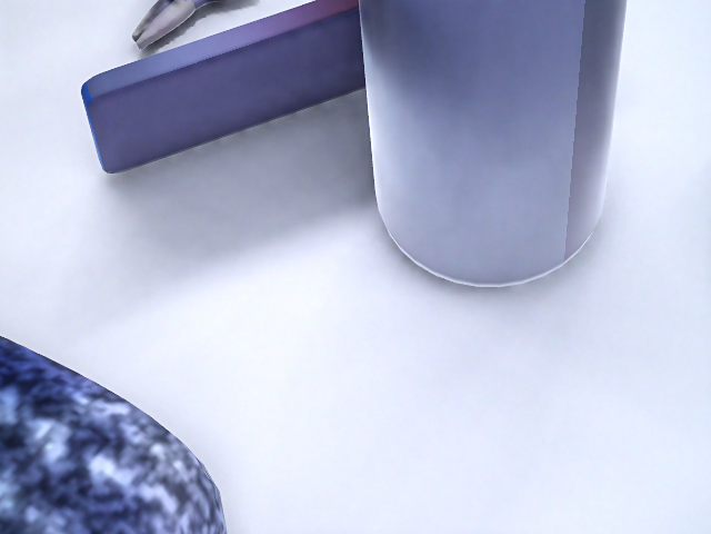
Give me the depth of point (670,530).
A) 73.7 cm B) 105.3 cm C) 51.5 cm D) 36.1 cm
C) 51.5 cm
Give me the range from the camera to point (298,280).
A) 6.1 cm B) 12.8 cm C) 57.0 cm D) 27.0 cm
C) 57.0 cm
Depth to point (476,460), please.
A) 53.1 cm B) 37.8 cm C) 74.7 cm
A) 53.1 cm
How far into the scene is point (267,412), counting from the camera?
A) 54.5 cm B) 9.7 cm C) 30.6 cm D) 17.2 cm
A) 54.5 cm
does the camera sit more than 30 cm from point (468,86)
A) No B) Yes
B) Yes
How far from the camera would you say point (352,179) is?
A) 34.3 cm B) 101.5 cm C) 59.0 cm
C) 59.0 cm
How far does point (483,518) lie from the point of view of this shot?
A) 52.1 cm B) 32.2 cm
A) 52.1 cm
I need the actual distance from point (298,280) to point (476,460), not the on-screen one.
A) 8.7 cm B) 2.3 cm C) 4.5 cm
A) 8.7 cm
